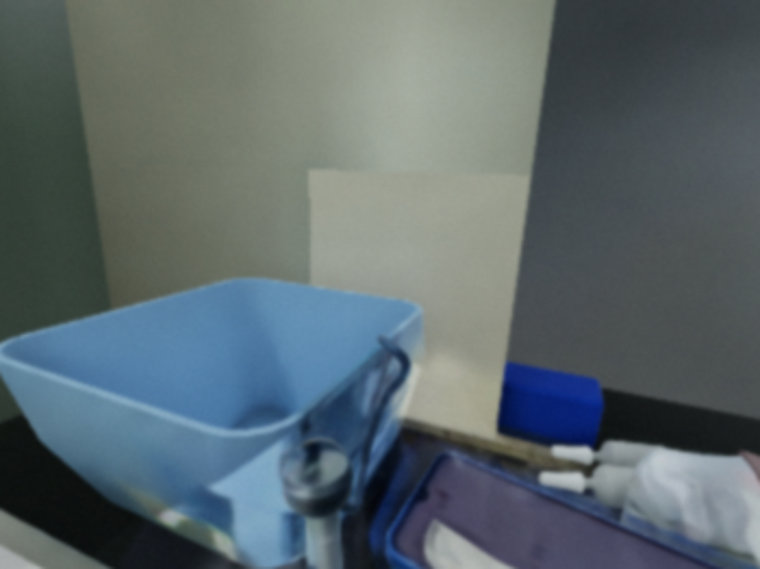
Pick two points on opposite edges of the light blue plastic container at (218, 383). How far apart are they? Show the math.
Real size: about 19.7 cm
Edges: (6, 385), (392, 443)
Size in pixels = sqrt((392 - 6)^2 + (443 - 385)^2) = 390 px
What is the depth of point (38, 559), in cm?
15.1
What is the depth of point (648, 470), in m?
0.221
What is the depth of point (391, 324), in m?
0.267
